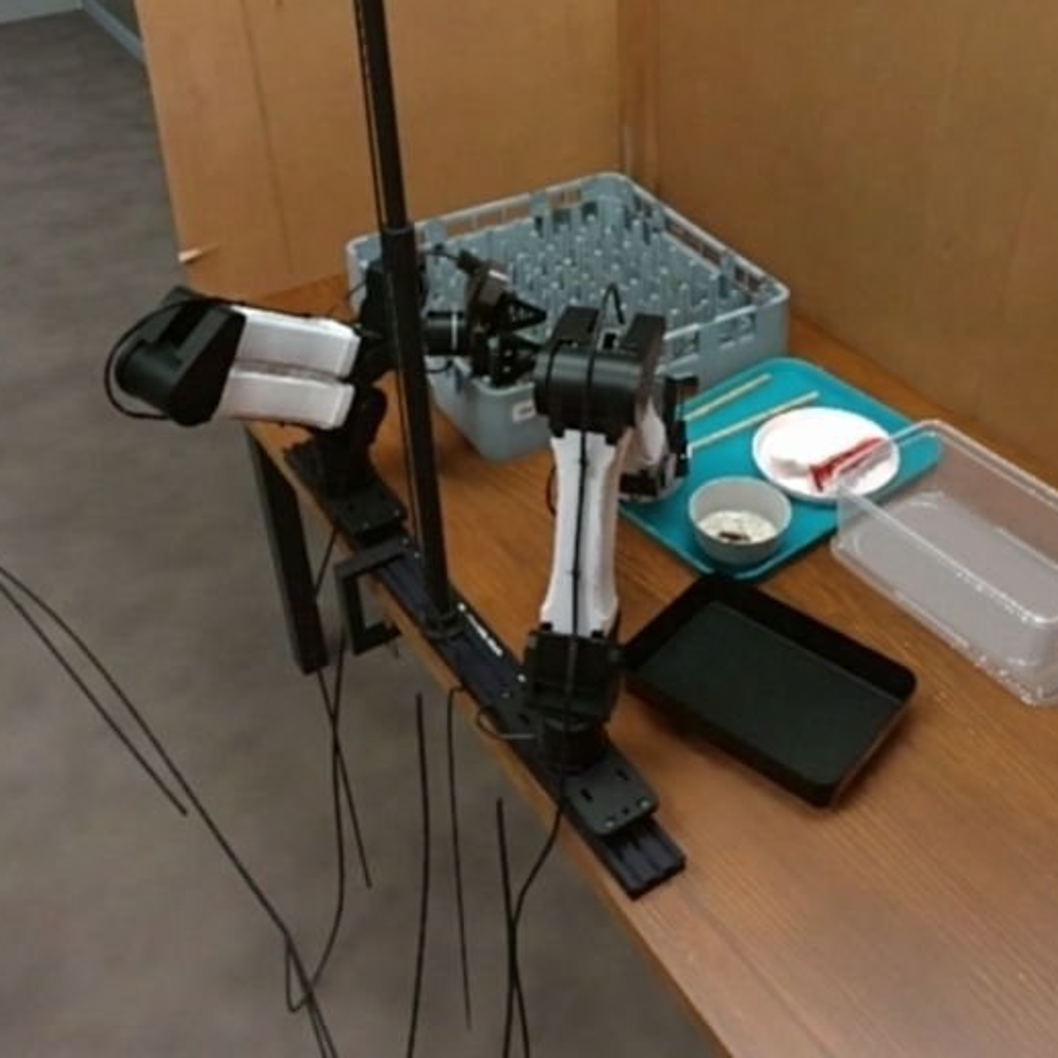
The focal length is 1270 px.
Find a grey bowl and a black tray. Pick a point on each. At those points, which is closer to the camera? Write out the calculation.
Grey bowl: pixel (717, 501), depth ≈ 155.4 cm
Black tray: pixel (705, 677), depth ≈ 135.2 cm
Depths: 135.2 < 155.4
Closer: black tray
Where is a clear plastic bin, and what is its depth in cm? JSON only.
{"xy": [899, 503], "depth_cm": 157.7}
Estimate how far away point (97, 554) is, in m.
2.623
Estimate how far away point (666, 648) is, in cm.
138.6
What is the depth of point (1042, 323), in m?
1.568
